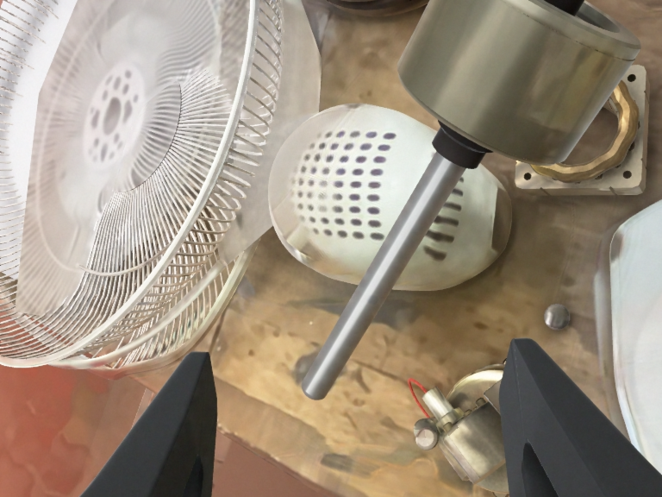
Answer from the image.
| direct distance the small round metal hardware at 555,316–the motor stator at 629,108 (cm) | 13.2 |
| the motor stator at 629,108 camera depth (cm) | 39.6 |
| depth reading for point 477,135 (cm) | 14.1 |
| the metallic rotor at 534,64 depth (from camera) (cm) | 13.3 |
